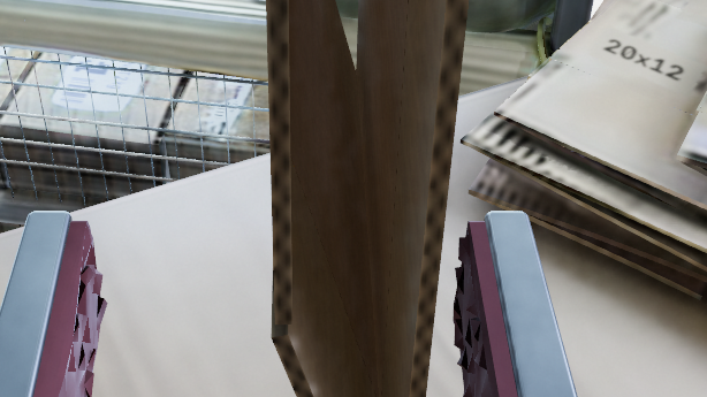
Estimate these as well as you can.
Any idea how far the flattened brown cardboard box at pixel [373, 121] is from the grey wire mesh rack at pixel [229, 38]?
69.9 centimeters
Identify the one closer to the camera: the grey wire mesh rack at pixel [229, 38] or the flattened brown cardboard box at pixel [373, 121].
the flattened brown cardboard box
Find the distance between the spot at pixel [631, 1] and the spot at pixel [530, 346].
58.3 centimeters
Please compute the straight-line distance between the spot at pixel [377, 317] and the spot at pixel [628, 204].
30.2 centimeters
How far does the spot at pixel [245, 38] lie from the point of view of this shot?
96.8 centimeters
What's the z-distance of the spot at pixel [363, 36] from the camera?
33.9 centimeters
